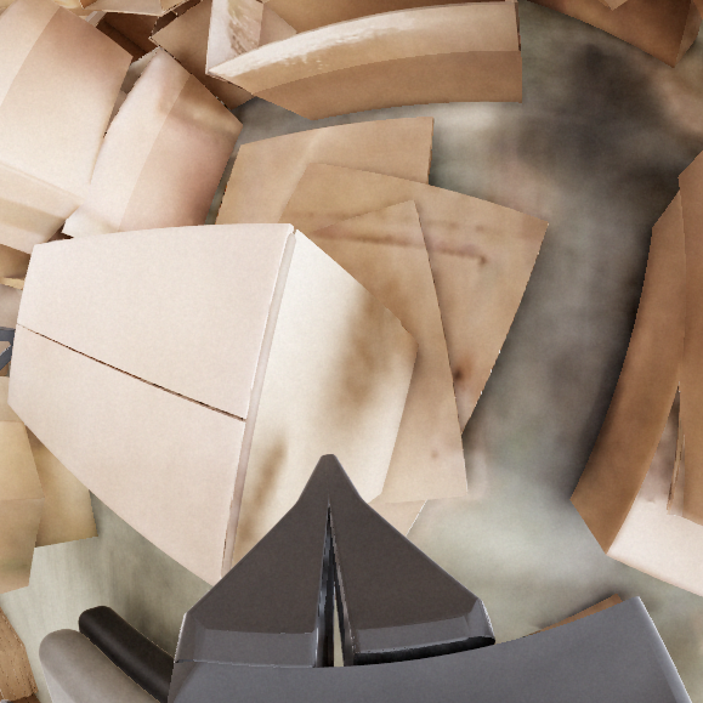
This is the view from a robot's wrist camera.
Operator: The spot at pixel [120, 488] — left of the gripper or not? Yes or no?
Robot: yes
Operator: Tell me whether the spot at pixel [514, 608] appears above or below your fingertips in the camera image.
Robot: The spot at pixel [514, 608] appears below the fingertips in the camera image.
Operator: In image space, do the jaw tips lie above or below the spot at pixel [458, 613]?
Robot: In the image, the jaw tips are above the spot at pixel [458, 613].
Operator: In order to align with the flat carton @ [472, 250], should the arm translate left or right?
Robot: Easy: right.
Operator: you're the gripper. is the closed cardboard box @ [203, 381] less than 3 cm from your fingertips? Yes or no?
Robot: no
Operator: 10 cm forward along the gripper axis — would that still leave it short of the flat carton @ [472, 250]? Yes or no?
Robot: yes
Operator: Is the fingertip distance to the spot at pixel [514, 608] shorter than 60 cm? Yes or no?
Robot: yes
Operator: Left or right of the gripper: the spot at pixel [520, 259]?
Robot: Right, judging by the image.
